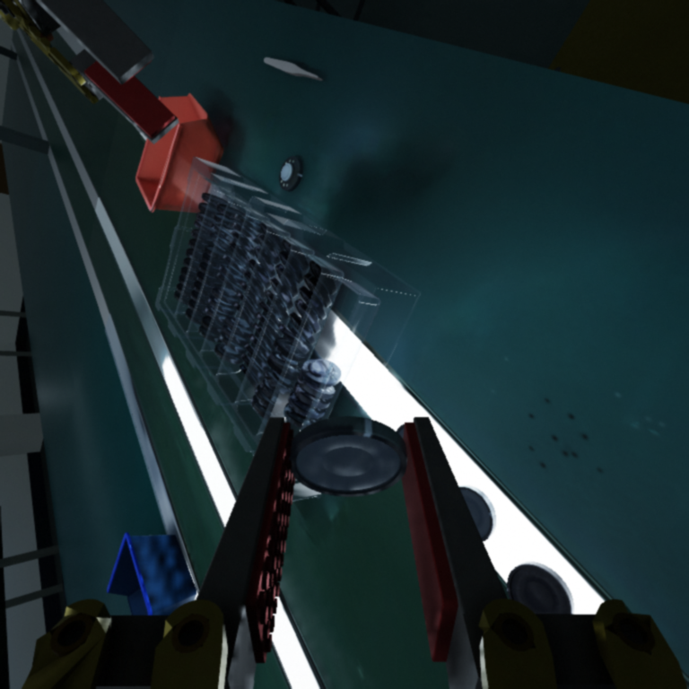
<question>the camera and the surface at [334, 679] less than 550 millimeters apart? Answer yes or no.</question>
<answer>yes</answer>
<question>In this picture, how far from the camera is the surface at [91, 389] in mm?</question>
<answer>About 983 millimeters.</answer>
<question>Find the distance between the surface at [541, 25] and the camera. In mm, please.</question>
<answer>I'd say 1004 millimeters.</answer>
